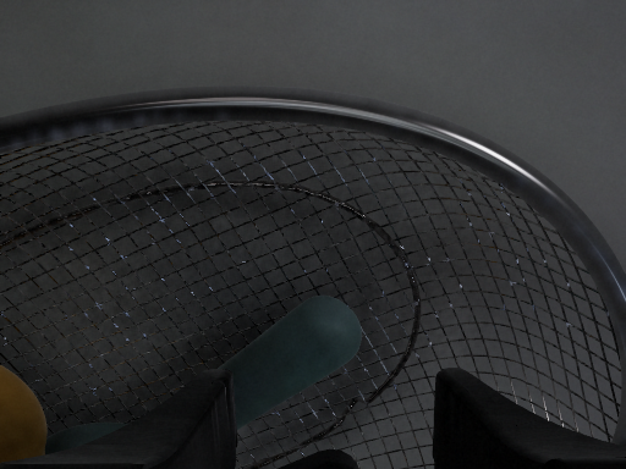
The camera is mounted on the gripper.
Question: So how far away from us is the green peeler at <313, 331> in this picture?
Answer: 202 mm or so.

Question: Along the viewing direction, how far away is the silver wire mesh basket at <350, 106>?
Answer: Maybe 127 mm.

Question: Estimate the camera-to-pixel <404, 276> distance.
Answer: 230 mm.

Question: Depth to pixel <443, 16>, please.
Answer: About 185 mm.

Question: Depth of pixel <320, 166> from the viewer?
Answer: The camera is 208 mm from pixel <320, 166>.

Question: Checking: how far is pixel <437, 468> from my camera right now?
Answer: Approximately 145 mm.

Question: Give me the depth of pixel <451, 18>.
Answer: Maybe 185 mm.

